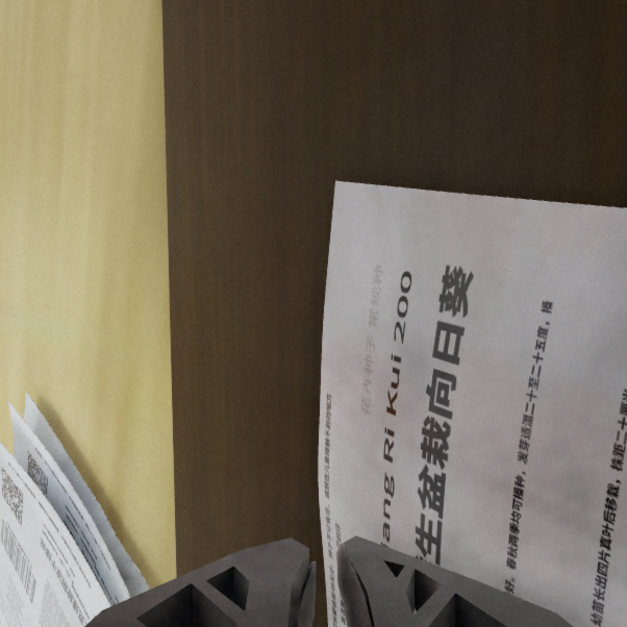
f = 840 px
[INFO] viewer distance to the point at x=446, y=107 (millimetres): 129
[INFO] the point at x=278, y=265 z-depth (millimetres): 170
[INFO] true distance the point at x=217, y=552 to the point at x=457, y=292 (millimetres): 107
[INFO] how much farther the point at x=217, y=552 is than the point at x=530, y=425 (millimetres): 87
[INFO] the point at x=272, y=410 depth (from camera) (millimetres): 178
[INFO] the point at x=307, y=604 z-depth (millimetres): 112
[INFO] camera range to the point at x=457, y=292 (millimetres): 128
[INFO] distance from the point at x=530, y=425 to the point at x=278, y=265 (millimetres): 69
